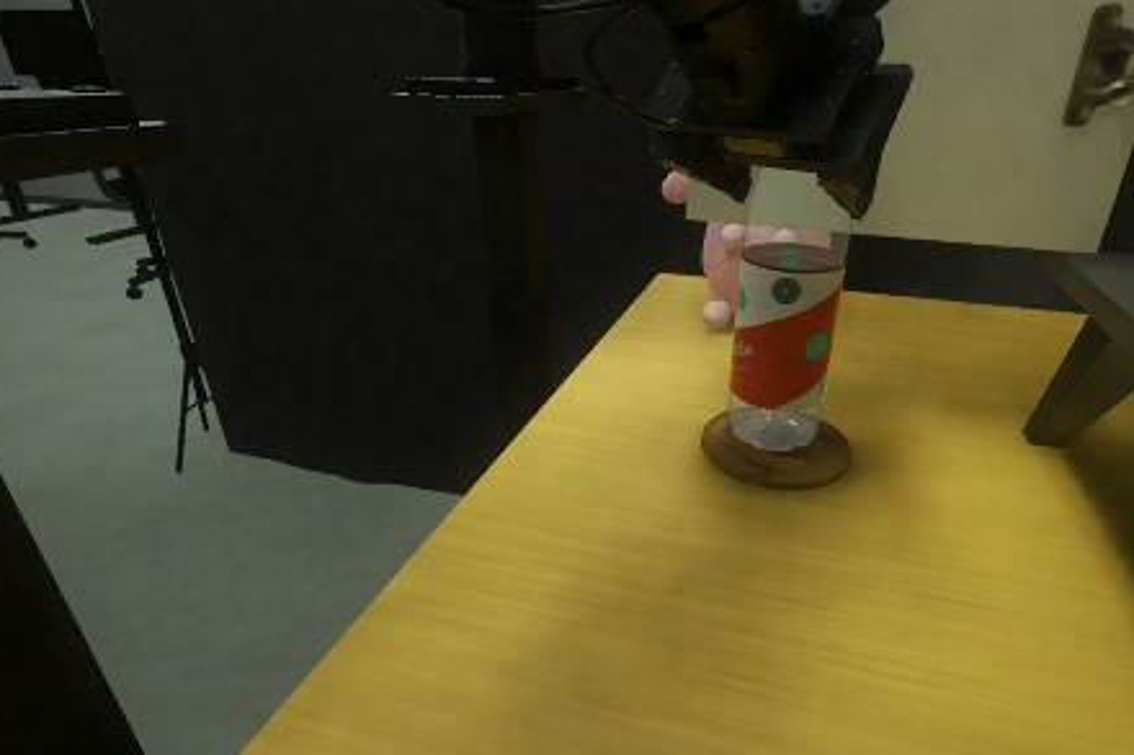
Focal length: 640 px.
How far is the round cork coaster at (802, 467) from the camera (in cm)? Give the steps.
True size ~ 9.9 cm
Edge pixels: (701, 444), (850, 461)
Size in pixels = sqrt((850 - 701)**2 + (461 - 444)**2) = 150 px
Depth = focal length * true size / size in pixels = 640 * 9.9 / 150 = 42.2 cm
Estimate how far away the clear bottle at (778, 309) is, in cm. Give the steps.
True size ~ 6.1 cm
Edge pixels: (737, 304), (837, 318)
Size in pixels = sqrt((837 - 737)**2 + (318 - 304)**2) = 101 px
Depth = focal length * true size / size in pixels = 640 * 6.1 / 101 = 38.7 cm
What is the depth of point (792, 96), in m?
0.289
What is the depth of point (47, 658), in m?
0.232
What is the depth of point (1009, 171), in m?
0.390
